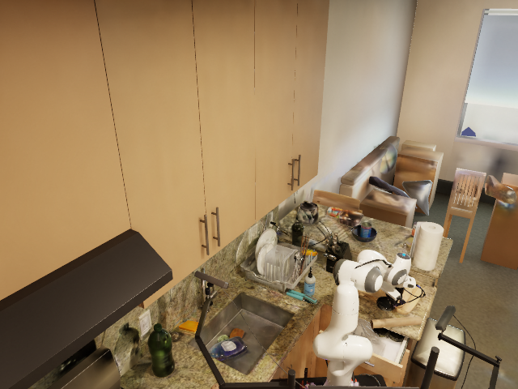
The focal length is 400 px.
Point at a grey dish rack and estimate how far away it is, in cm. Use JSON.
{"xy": [247, 265], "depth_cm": 268.4}
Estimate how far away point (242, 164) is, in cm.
188.0
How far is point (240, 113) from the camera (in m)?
1.771
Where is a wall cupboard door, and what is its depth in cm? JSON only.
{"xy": [307, 20], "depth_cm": 208.9}
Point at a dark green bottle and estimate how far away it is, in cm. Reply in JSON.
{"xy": [155, 348], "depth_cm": 185.8}
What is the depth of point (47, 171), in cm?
106.4
